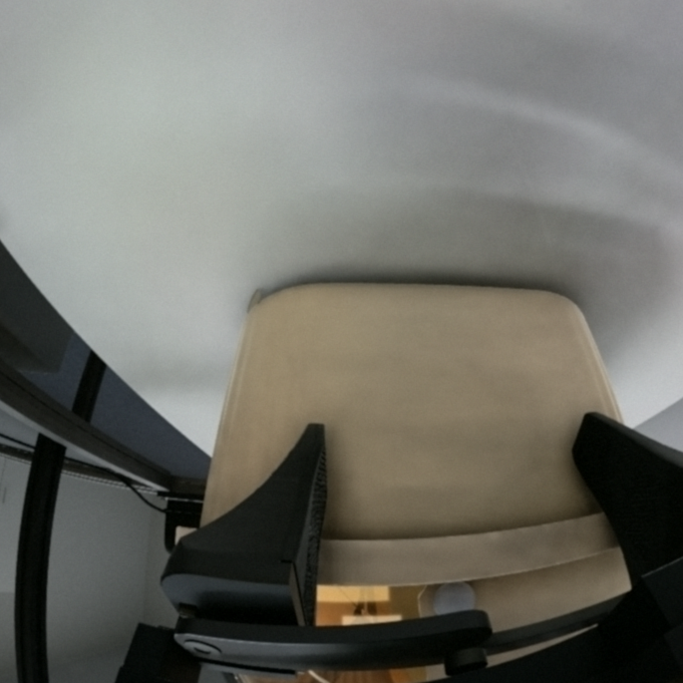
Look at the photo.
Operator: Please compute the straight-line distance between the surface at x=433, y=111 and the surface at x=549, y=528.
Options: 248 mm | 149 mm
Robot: 149 mm
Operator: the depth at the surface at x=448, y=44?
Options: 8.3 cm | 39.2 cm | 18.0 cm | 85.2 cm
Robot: 8.3 cm
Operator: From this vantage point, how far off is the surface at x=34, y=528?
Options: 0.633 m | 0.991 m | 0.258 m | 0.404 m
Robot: 0.258 m
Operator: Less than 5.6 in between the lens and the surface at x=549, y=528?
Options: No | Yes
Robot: Yes
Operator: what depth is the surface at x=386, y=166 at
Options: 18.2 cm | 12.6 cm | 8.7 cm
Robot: 12.6 cm
